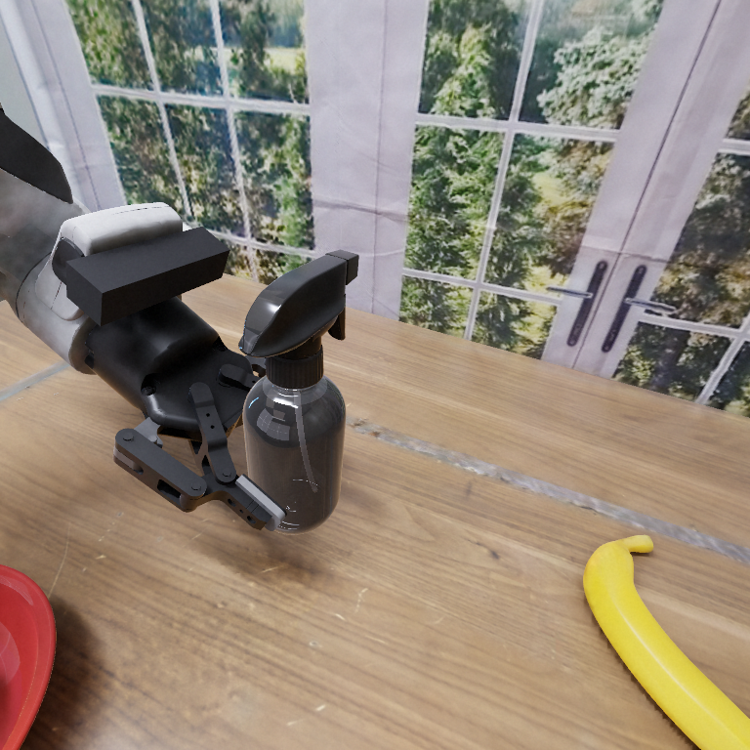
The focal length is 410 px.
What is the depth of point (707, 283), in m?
0.499
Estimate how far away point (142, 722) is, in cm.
23.4
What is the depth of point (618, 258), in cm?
51.4
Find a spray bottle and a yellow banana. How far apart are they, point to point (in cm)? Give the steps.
Spray bottle: pixel (294, 465), depth ≈ 23.4 cm
Yellow banana: pixel (718, 729), depth ≈ 23.4 cm
Offset across the image ≈ 28.8 cm
Depth offset = 23.4 - 23.4 = 0.0 cm
Distance = √(offset across the image² + depth offset²) = √(28.8² + 0.0²) = 28.8 cm
